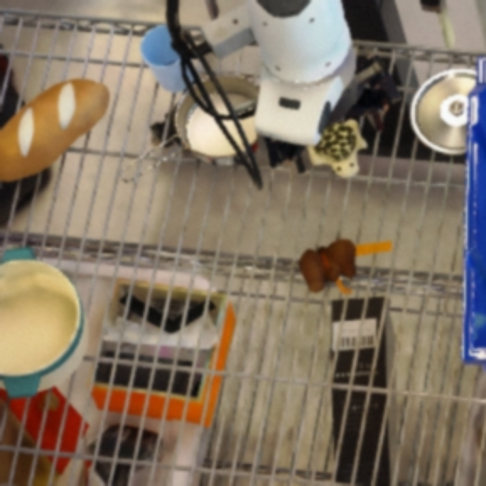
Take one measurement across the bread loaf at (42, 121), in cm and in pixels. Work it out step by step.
True size ≈ 6.1 cm
Opposite edges: (27, 104), (67, 148)
Size in pixels = √((67 - 27)² + (148 - 104)²) = 59 px
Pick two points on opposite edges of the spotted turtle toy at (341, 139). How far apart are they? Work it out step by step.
True size ≈ 5.2 cm
Opposite edges: (330, 165), (350, 120)
Size in pixels = √((350 - 330)² + (165 - 120)²) = 49 px
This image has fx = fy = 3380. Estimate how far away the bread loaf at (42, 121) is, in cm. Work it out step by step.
Distance from the camera = focal length · true size / size in pixels = 3380 · 6.1 / 59 = 349.5 cm
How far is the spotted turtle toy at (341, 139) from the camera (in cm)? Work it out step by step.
Distance from the camera = focal length · true size / size in pixels = 3380 · 5.2 / 49 = 358.7 cm
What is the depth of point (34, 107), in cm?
344.3
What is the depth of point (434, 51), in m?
3.471
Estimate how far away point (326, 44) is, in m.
3.171
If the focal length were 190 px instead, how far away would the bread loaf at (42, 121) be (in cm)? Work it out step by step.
Distance from the camera = focal length · true size / size in pixels = 190 · 6.1 / 59 = 19.6 cm
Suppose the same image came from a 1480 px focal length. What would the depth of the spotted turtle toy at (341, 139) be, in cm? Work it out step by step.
Distance from the camera = focal length · true size / size in pixels = 1480 · 5.2 / 49 = 157.1 cm
